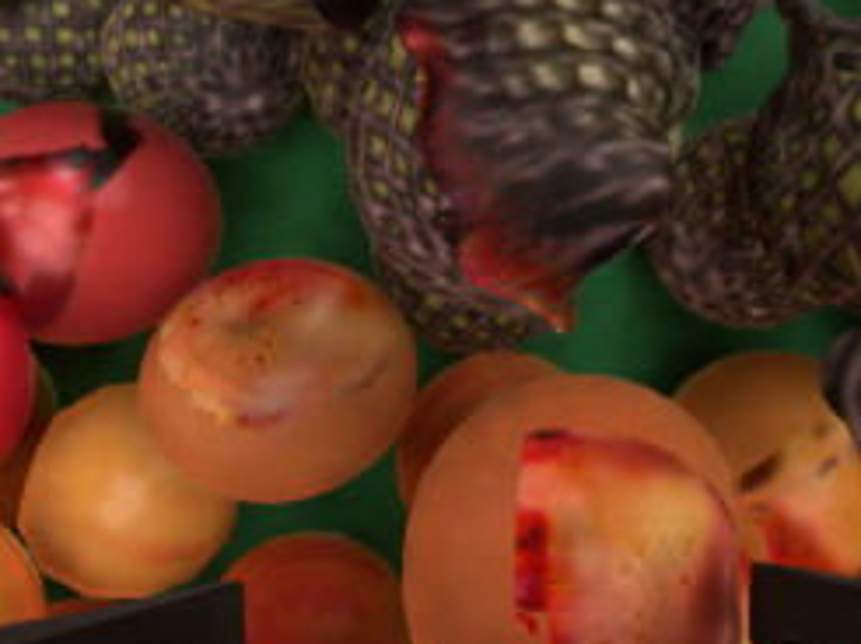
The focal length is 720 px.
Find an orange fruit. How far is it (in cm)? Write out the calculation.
Position in the image: (281, 404)
Edges: (140, 381), (415, 381)
Span in pixels = 415 - 140 = 275 px
Real span ≈ 7.7 cm
Depth = focal length · real span / span in pixels = 720 · 7.7 / 275 = 20.2 cm
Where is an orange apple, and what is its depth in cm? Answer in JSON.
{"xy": [537, 586], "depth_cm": 12.4}
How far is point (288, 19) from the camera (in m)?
0.149
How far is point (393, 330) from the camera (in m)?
0.217
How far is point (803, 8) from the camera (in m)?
0.173
